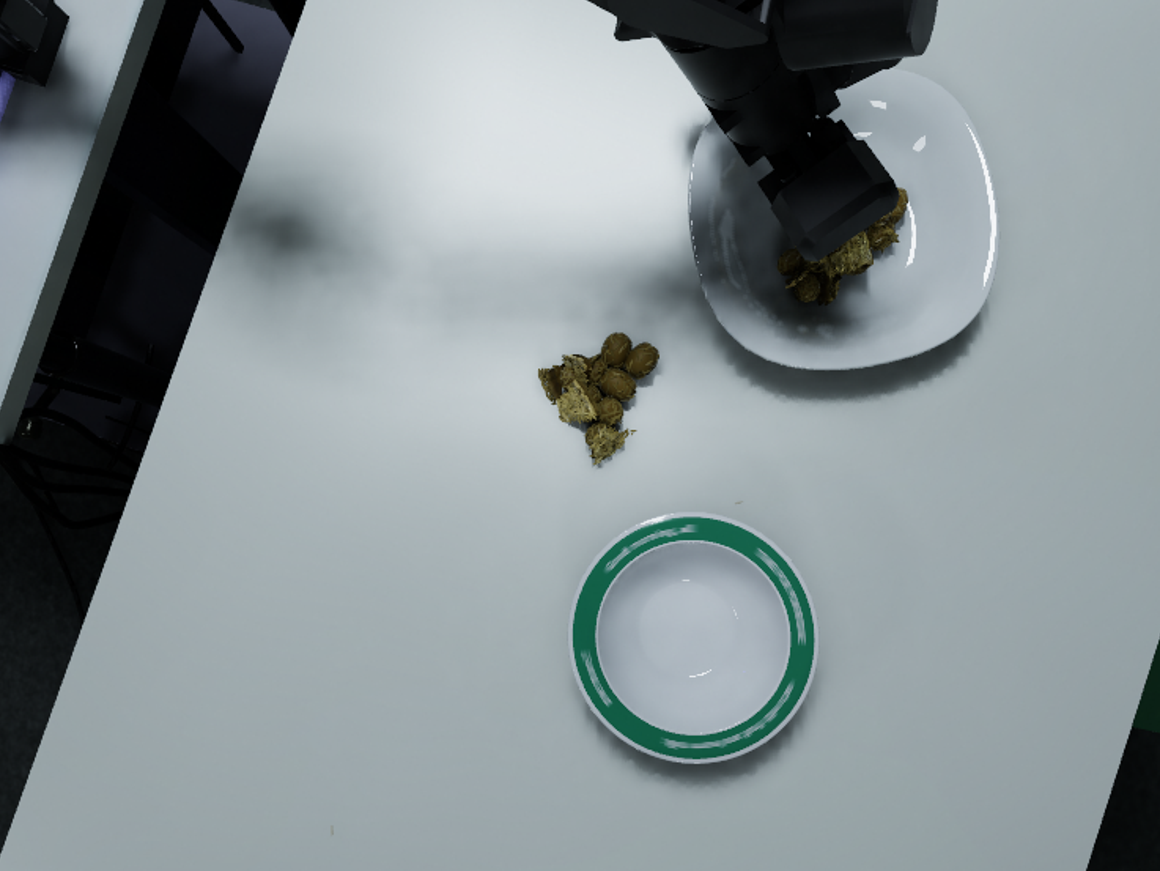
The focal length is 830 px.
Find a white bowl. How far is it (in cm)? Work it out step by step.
Location: (726, 618)
Opposite edges: (568, 637), (819, 637)
Size in pixels = 819 - 568 = 251 px
True size ≈ 16.7 cm
Depth = focal length × true size / size in pixels = 830 × 16.7 / 251 = 55.2 cm
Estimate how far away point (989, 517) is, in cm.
59.6
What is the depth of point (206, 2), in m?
1.018
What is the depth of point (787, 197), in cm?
48.8
